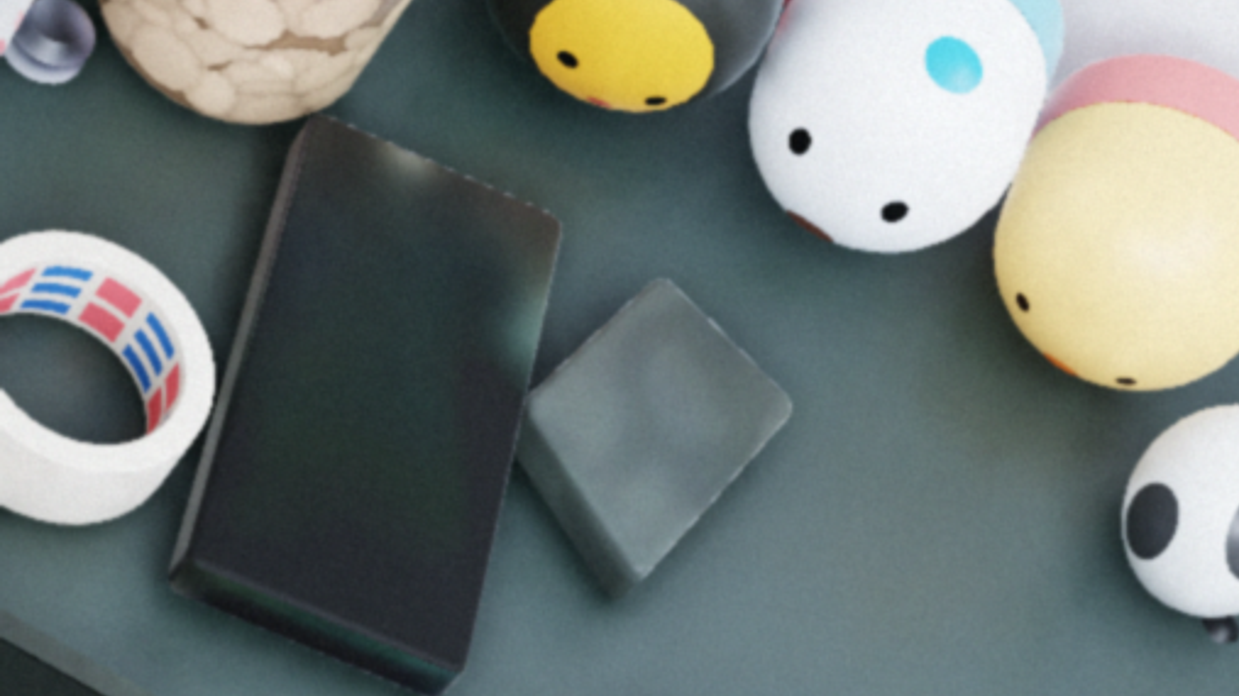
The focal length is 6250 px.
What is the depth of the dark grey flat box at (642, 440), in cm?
216.6
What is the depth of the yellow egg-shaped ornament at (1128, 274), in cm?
227.5
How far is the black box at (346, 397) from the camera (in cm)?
217.4
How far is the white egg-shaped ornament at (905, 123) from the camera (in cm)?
223.5
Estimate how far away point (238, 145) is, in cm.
219.0
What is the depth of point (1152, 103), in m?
2.260
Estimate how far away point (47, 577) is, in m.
2.071
